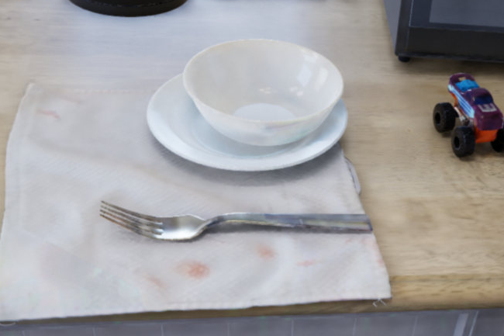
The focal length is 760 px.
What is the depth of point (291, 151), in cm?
63.0
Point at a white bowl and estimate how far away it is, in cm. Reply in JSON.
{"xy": [294, 102], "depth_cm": 69.7}
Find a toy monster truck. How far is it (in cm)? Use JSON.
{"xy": [479, 99], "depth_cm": 66.5}
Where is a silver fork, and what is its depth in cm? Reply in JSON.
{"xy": [192, 227], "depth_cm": 56.3}
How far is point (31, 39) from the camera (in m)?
0.763
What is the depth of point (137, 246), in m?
0.549
